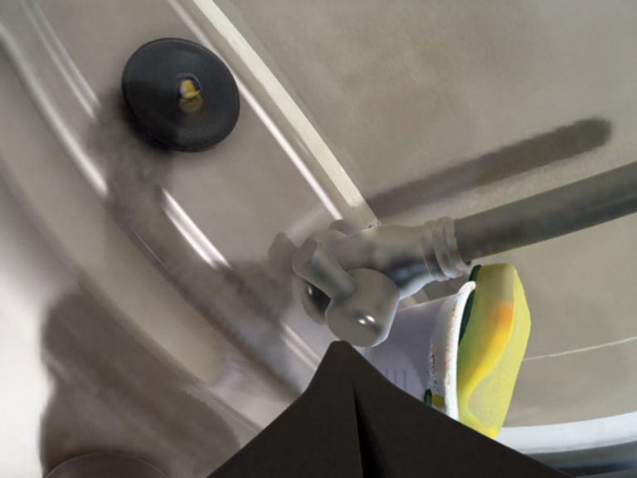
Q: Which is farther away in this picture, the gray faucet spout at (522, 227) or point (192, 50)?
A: Point (192, 50).
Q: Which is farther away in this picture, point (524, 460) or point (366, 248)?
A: Point (366, 248).
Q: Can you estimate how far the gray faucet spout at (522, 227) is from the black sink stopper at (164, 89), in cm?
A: 14.6 cm.
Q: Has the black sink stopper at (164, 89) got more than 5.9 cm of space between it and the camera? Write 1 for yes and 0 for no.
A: 1
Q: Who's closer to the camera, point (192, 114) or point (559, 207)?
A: Point (559, 207).
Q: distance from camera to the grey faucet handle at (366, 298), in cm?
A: 11.6 cm.
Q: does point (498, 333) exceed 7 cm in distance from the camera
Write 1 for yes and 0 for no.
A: 1
